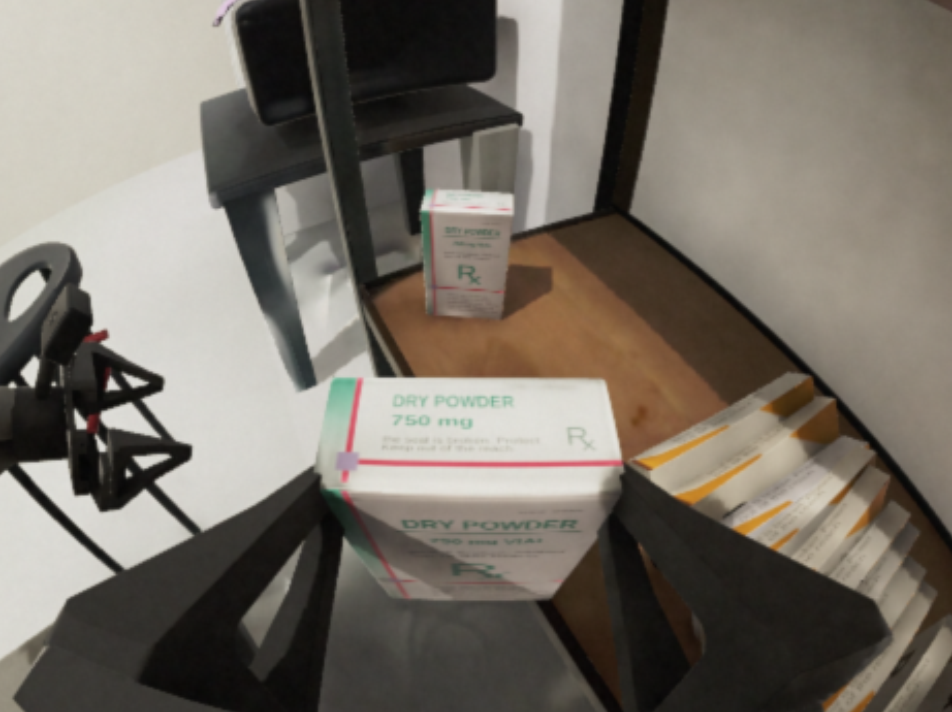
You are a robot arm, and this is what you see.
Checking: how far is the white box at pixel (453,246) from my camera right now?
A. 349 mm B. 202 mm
A.
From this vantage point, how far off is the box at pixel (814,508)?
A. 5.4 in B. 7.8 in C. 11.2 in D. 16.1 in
B.
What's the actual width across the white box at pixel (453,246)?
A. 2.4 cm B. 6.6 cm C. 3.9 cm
B.
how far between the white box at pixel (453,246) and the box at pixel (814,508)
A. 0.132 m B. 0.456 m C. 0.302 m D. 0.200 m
C.
